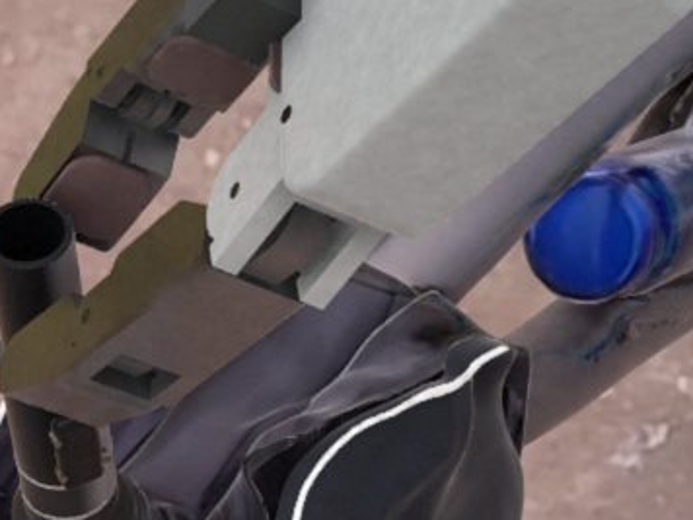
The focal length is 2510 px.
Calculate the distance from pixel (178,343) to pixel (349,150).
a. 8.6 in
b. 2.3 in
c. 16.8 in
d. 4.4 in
d
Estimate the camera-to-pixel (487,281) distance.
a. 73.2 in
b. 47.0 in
a
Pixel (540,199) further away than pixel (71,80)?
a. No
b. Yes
a
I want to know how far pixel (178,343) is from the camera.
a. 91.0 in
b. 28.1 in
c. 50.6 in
b
